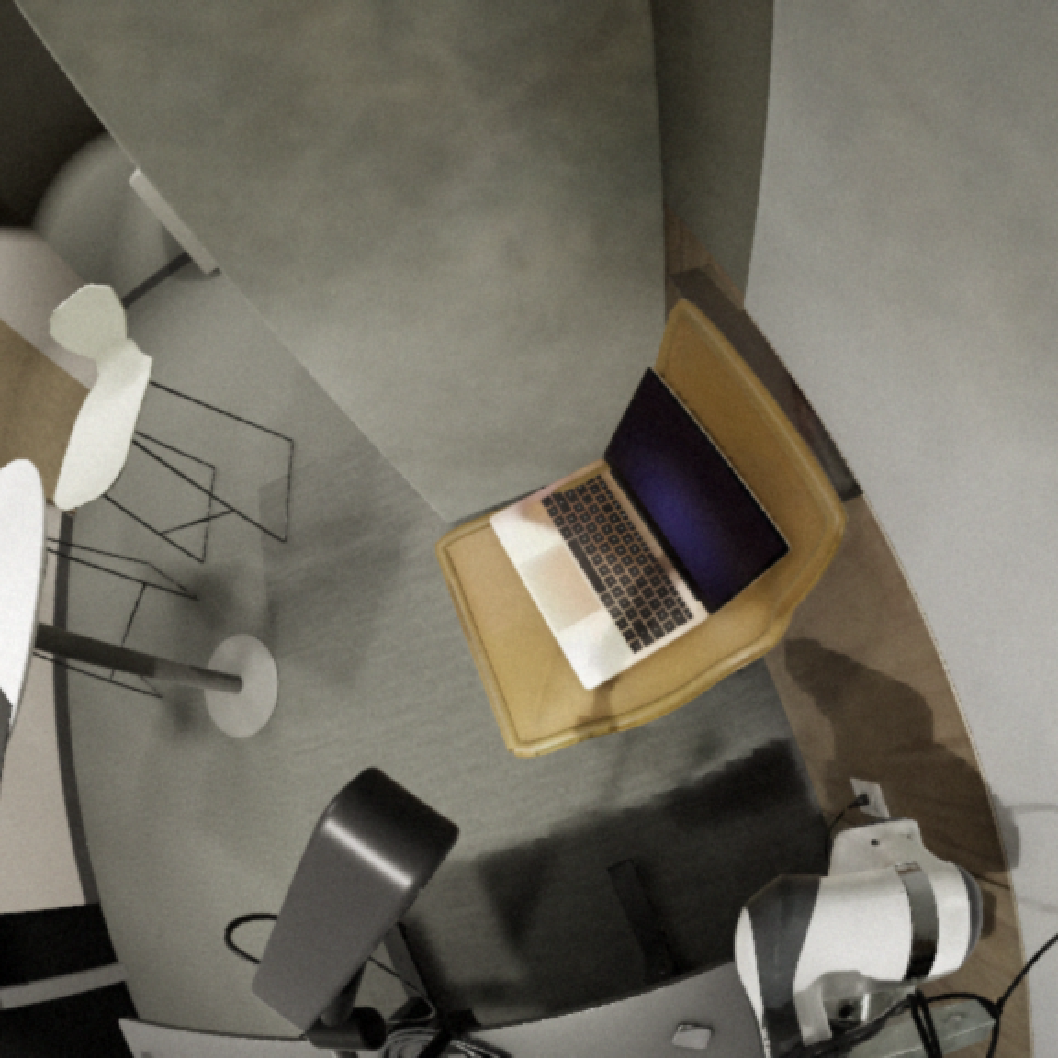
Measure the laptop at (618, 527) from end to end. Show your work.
Actual span ≈ 30.7 cm
Edges: (574, 472), (697, 625)
Span in pixels = √((697 - 574)² + (625 - 472)²) = 196 px
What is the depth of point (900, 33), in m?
0.216
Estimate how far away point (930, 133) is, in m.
0.259
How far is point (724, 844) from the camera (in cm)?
123.4
